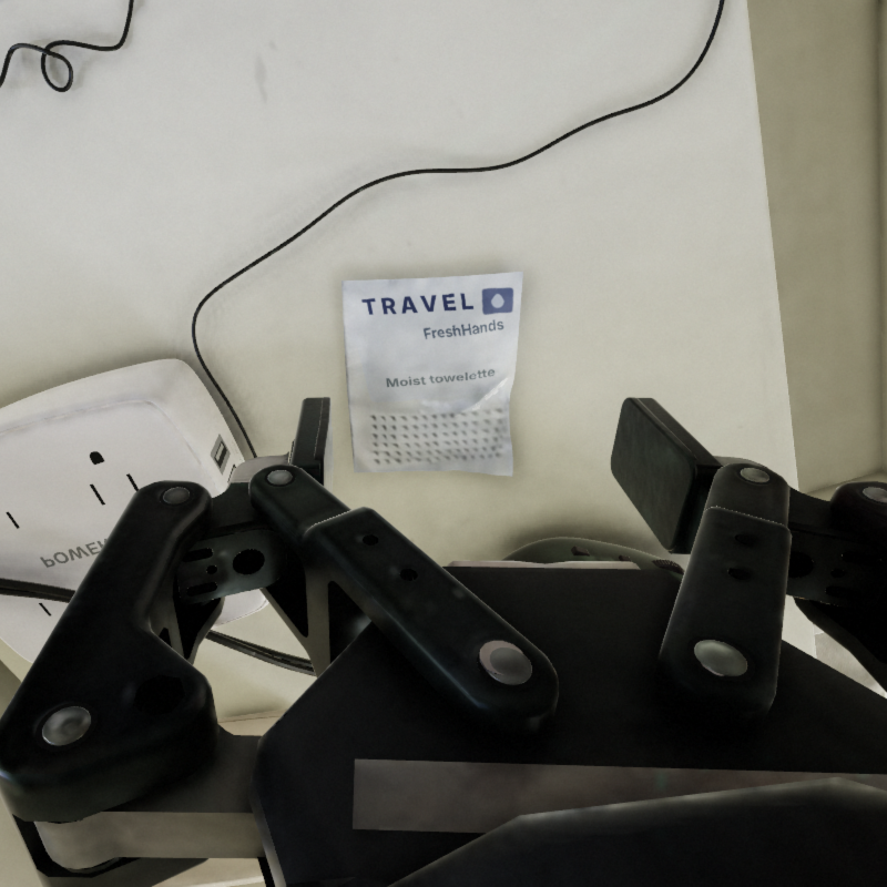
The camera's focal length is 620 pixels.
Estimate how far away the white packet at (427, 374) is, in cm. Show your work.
Real size: about 6.0 cm
Edge pixels: (345, 374), (514, 374)
Size in the image = 514 - 345 = 169 px
Distance from the camera = focal length * real size / size in the image = 620 * 6.0 / 169 = 22.0 cm
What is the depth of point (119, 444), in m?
0.195
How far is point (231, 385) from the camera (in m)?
0.228
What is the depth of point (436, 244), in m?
0.204
